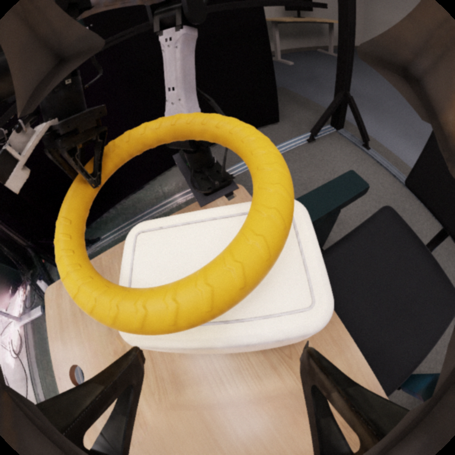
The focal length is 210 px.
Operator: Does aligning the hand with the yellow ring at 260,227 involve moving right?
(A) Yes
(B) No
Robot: A
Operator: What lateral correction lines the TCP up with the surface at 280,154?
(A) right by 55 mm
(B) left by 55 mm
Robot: A
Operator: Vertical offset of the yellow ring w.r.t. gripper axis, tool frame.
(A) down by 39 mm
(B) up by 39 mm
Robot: B
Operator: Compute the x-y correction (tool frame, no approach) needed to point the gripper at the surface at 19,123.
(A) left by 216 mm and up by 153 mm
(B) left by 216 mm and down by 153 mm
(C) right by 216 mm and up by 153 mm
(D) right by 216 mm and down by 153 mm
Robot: A
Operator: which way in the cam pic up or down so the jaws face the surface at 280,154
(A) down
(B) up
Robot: B
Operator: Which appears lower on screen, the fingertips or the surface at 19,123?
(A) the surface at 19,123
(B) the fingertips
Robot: B
